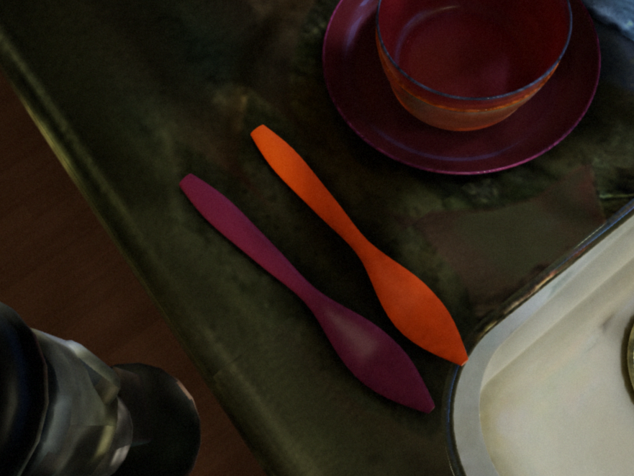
[INFO] camera depth of the orange utensil at [408, 292]: 36.9 cm
[INFO] camera depth of the spot at pixel [270, 258]: 37.8 cm
[INFO] camera depth of the spot at pixel [358, 28]: 44.0 cm
[INFO] camera depth of the pink utensil at [365, 346]: 36.1 cm
[INFO] camera depth of the bowl at [478, 119]: 37.0 cm
[INFO] camera depth of the spot at pixel [296, 189]: 39.6 cm
